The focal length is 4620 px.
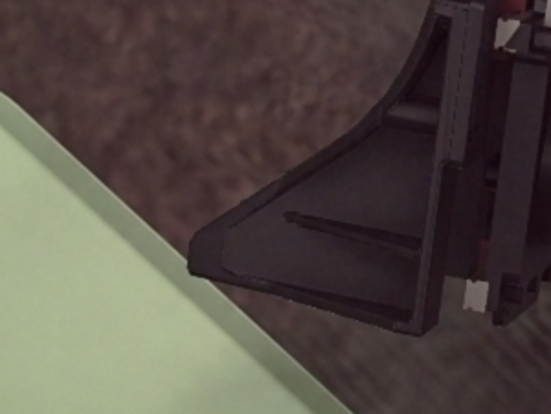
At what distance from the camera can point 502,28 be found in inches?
52.37

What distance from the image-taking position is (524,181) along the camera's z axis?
1.342 m

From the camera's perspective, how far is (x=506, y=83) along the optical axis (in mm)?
1360

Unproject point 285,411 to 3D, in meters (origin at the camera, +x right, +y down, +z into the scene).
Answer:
(0.003, 0.064, 1.460)

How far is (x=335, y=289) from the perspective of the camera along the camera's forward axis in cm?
136.4

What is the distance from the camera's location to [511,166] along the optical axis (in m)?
1.342

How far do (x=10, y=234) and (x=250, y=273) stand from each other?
0.122 meters

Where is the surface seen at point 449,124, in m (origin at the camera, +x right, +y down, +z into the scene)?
(0.050, -0.024, 1.327)

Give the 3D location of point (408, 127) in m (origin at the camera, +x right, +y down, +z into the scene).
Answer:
(0.039, -0.023, 1.338)

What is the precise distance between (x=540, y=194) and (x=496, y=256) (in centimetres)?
2.3

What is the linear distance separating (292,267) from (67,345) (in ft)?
0.396

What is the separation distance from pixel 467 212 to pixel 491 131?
0.207 feet

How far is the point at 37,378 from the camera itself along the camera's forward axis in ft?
4.787

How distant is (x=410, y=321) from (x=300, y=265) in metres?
0.043

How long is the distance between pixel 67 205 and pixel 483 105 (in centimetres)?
17.4

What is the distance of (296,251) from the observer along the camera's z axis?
1.365 metres

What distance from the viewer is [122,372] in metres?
1.460

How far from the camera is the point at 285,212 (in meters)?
1.364
